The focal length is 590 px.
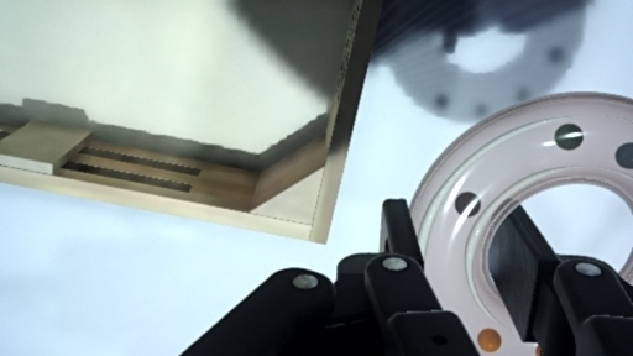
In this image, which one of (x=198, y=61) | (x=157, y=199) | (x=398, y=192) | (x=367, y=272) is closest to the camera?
(x=367, y=272)

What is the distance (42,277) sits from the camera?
33.8 cm

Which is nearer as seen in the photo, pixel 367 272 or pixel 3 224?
pixel 367 272

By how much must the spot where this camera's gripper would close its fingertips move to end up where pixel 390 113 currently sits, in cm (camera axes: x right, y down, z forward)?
(0.0, -4.7, 12.8)

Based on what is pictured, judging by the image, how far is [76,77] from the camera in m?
0.289

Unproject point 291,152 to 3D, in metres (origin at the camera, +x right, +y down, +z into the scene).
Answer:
(-0.013, -0.013, 0.301)

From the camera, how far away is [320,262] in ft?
1.081

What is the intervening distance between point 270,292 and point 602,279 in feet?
0.217

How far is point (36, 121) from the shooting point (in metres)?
0.295

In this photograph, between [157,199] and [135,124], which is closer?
[157,199]

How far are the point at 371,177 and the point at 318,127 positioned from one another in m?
0.040

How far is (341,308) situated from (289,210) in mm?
143

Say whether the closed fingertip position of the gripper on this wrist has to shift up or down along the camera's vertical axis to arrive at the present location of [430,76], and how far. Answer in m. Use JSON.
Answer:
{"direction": "up", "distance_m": 0.064}

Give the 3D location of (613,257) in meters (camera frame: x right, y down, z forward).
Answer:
(0.162, 0.044, 0.324)

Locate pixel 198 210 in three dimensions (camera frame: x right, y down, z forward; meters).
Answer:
(-0.052, 0.014, 0.261)

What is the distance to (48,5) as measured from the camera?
0.277 m

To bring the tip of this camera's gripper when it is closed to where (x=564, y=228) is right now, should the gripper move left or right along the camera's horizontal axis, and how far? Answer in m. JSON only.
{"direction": "right", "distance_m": 0.096}

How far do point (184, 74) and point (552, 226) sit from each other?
8.14 inches

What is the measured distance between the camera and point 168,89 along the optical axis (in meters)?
0.290

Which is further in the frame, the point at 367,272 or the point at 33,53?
the point at 33,53

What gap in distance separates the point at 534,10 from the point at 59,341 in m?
0.320

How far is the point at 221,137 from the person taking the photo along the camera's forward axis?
299mm

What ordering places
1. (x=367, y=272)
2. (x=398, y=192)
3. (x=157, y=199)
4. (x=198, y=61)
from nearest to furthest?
(x=367, y=272) < (x=157, y=199) < (x=198, y=61) < (x=398, y=192)

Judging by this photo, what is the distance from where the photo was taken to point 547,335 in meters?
0.127

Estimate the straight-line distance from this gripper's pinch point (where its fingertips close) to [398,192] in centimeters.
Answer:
14.4

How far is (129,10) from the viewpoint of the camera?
277 mm

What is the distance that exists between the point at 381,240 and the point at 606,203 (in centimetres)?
20.1
